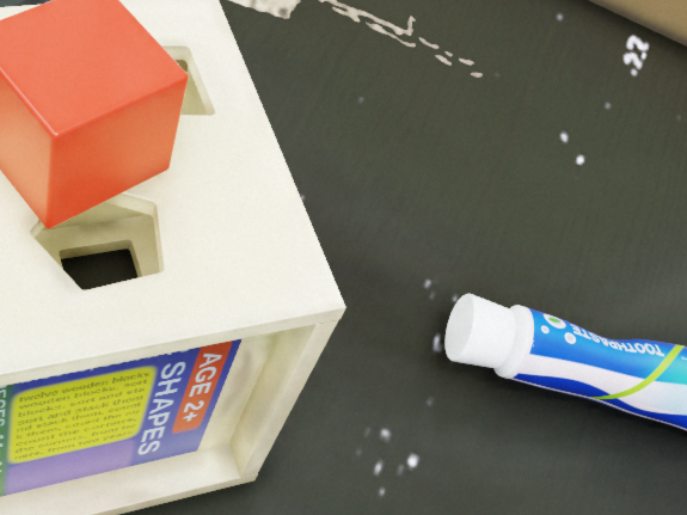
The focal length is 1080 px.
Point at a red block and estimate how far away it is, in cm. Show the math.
Location: (80, 75)
Edges: (31, 8), (123, 192)
Apparent size = √((123 - 31)² + (192 - 8)²) = 206 px
Physical size ≈ 6.2 cm
Depth = focal length × physical size / apparent size = 1080 × 6.2 / 206 = 32.5 cm
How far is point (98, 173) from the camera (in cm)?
32.2
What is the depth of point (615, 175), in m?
0.594
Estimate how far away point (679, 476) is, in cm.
48.9
